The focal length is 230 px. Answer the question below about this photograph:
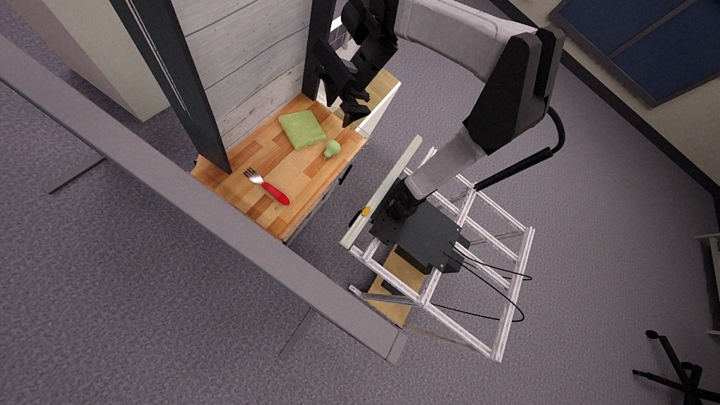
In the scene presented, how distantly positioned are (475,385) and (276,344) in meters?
1.030

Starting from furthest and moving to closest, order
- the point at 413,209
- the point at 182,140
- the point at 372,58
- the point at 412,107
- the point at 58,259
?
the point at 412,107, the point at 182,140, the point at 58,259, the point at 413,209, the point at 372,58

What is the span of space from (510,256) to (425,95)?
4.685ft

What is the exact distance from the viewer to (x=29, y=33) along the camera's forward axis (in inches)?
42.40

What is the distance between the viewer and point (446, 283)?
1.343 m

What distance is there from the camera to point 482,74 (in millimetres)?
294

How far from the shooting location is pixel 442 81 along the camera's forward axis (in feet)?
6.305

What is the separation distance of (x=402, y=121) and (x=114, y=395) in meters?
1.871

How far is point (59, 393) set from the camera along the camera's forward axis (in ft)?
2.517

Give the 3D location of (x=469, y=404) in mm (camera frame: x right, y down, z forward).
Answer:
(544, 1005, 1166)

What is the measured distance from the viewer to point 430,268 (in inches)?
43.51

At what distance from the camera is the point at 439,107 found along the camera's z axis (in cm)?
180.8

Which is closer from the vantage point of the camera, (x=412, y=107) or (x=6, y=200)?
(x=6, y=200)

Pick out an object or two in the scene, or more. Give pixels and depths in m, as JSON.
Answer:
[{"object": "green cloth", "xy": [299, 125], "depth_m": 0.670}, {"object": "red handled fork", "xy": [256, 180], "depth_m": 0.589}, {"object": "white cupboard", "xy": [375, 110], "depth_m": 0.948}]

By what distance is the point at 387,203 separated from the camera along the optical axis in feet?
2.118

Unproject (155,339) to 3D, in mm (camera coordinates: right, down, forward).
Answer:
(-768, 514, 882)

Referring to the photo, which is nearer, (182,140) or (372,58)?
(372,58)

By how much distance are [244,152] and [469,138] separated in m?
0.528
